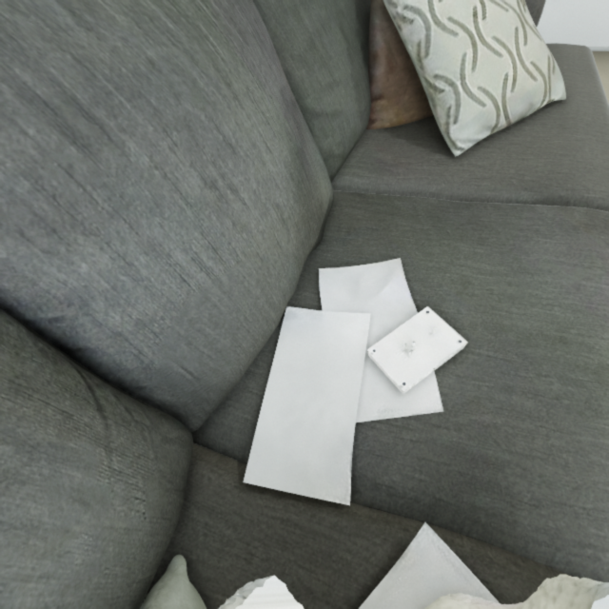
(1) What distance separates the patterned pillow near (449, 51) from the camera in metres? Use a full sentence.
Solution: Seen from the camera, the patterned pillow near (449, 51) lies at a depth of 0.728 m.
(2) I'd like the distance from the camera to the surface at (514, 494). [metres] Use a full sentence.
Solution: The distance from the camera to the surface at (514, 494) is 0.405 m.
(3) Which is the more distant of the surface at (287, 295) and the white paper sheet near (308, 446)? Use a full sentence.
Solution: For the surface at (287, 295) versus the white paper sheet near (308, 446), the deeper object is the surface at (287, 295).
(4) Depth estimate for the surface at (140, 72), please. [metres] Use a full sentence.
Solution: The scene depth at the surface at (140, 72) is 0.356 m.
